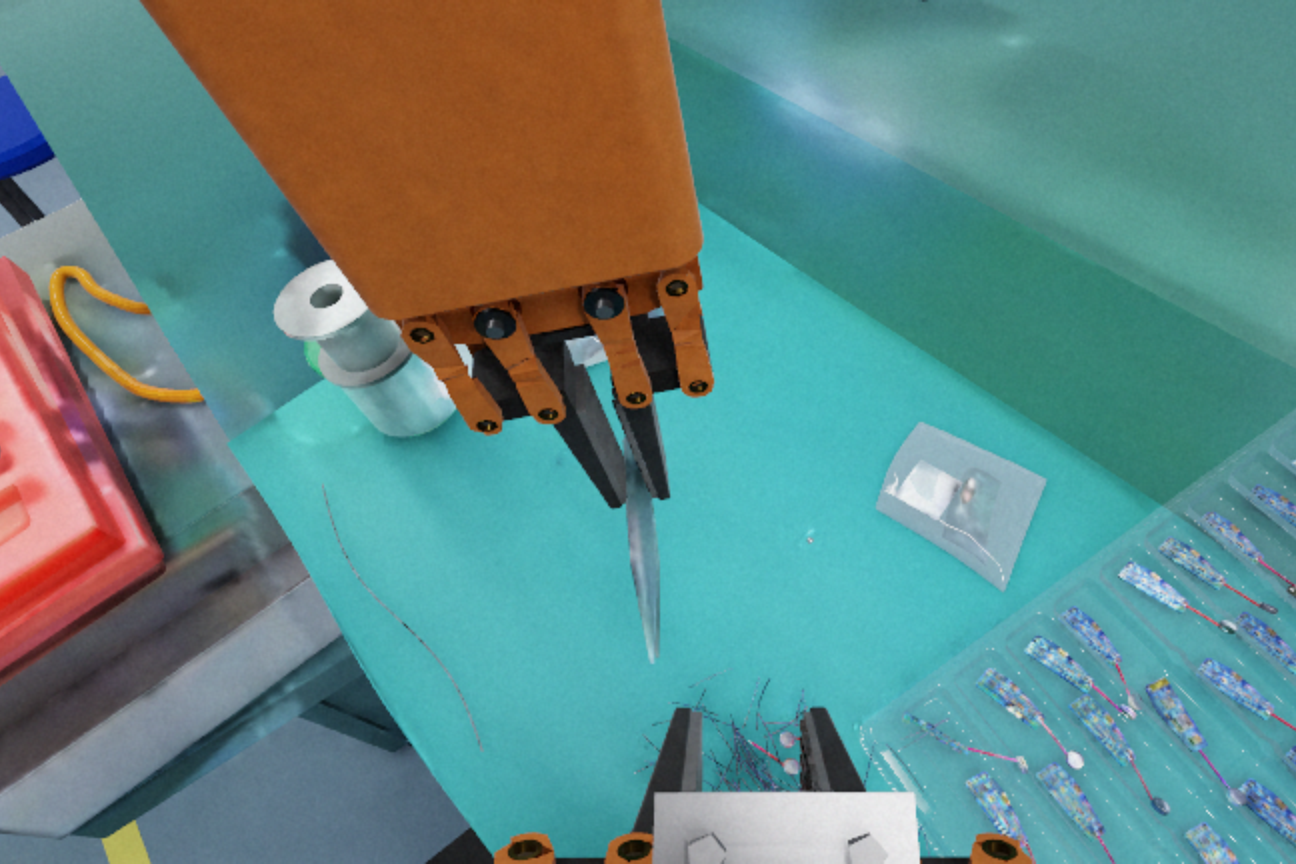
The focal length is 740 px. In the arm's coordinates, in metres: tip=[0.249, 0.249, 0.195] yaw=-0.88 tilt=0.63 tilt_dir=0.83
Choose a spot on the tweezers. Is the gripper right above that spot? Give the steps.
Tweezers: at (641, 523)
Going straight down, the gripper lands at: (775, 806)
Offset right in the image ≈ -0.043 m
Offset up in the image ≈ 0.085 m
Image right, in the arm's axes = (cos(yaw), sin(yaw)) = (cos(-0.88), sin(-0.88)) = (0.637, -0.771)
Image up, in the arm's axes = (-sin(yaw), cos(yaw)) = (0.771, 0.637)
Move = offset right * image right + offset up * image up = -0.043 * (0.637, -0.771) + 0.085 * (0.771, 0.637) = (0.038, 0.087) m
Target = tip + move = (0.249, 0.249) + (0.038, 0.087) = (0.287, 0.336) m
Distance to move = sqrt(0.038^2 + 0.087^2) = 0.095 m
Lined up (within 0.02 m)? 0.095 >= 0.02, so no
